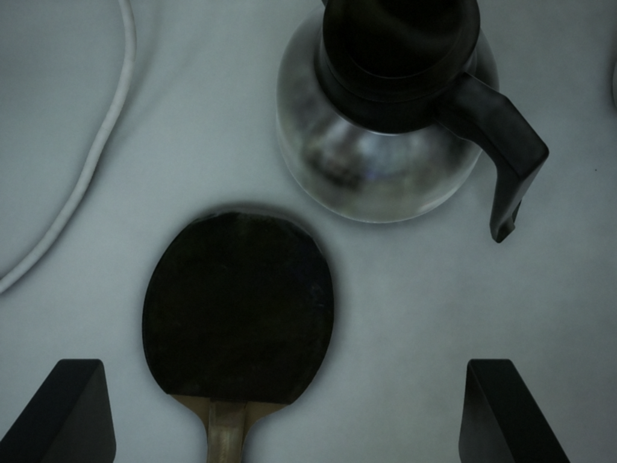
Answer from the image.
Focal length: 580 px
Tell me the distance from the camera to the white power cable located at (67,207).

That's 48.2 centimeters.

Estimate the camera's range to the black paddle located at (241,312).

Depth: 45.2 centimeters.

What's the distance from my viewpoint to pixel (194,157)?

Approximately 49.6 centimeters.

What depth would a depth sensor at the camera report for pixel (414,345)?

Its depth is about 45.4 centimeters.

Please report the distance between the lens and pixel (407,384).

I'd estimate 44.8 centimeters.

